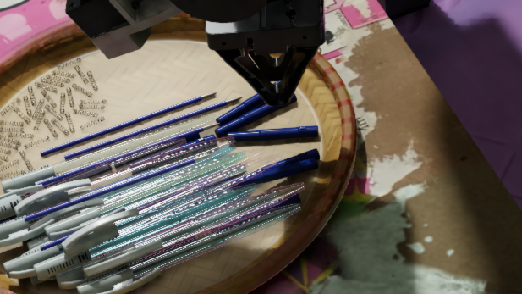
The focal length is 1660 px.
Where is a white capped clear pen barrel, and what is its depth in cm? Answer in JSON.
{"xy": [73, 246], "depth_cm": 98.1}
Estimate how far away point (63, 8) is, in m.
1.162
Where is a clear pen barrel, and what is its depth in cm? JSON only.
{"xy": [28, 208], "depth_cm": 101.8}
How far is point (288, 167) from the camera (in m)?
1.017
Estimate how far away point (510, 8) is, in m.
1.505
